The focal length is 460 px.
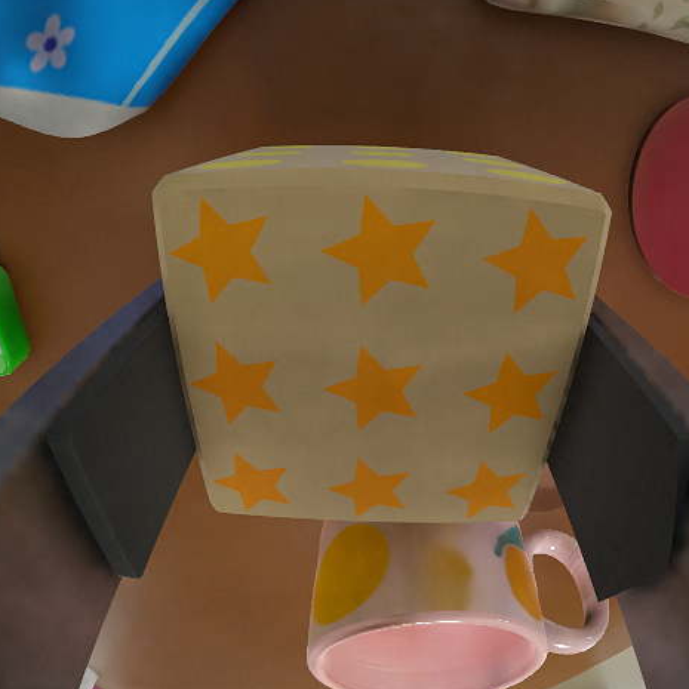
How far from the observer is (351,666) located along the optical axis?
17.2cm

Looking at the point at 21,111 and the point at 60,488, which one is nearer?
the point at 60,488

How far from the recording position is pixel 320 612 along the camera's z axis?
5.85 inches

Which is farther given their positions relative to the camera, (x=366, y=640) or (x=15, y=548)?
(x=366, y=640)

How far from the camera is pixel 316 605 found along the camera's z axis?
156 mm

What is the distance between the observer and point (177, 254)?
52mm

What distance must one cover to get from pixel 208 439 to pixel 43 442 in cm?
3.1

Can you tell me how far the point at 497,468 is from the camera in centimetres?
6.4

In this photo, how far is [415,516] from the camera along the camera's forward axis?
0.229 ft

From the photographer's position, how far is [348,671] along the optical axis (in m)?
0.168

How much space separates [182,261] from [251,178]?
0.042ft

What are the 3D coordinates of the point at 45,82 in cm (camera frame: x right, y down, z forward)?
(-8.1, -7.2, 9.3)

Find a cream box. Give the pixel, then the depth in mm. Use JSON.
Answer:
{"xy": [371, 260], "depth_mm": 51}

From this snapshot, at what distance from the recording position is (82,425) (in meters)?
0.038

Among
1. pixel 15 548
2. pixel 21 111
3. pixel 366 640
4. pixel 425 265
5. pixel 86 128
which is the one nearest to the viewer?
pixel 15 548

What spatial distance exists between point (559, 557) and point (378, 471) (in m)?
0.207

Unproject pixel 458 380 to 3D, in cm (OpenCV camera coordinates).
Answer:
(1.5, 0.4, 5.8)
